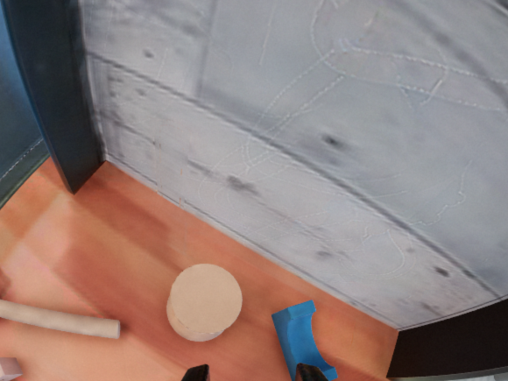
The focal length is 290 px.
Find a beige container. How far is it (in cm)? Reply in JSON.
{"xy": [211, 291], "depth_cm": 15.4}
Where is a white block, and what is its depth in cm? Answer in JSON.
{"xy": [0, 373], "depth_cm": 11.3}
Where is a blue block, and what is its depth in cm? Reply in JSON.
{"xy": [285, 321], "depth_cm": 18.2}
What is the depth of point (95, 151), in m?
0.216
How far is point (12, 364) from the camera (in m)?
0.130
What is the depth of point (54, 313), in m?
0.155
